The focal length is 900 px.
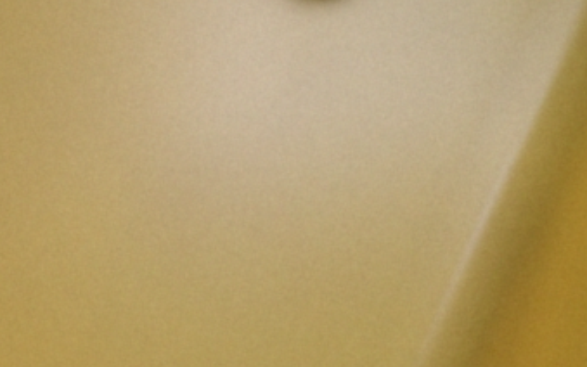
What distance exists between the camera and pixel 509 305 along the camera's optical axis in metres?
0.143

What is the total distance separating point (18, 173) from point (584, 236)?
0.093m

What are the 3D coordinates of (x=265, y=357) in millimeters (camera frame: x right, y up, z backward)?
(-5, -29, -154)

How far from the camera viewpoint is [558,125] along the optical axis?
0.148m

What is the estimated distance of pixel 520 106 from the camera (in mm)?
150

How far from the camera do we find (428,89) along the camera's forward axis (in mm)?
151

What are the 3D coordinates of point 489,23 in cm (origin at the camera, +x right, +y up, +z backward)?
(3.3, 2.7, -15.1)

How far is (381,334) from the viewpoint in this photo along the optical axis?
15.2cm

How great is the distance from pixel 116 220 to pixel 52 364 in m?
0.027

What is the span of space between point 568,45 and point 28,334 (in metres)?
0.104

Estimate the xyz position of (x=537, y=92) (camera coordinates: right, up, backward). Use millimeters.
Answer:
(40, 15, -150)

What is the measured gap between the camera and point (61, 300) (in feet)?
0.511

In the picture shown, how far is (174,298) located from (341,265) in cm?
2.9

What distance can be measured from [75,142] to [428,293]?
2.58 inches

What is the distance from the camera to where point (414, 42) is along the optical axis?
0.151m

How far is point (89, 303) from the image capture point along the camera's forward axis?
0.155 m

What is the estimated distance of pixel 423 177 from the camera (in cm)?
15.2
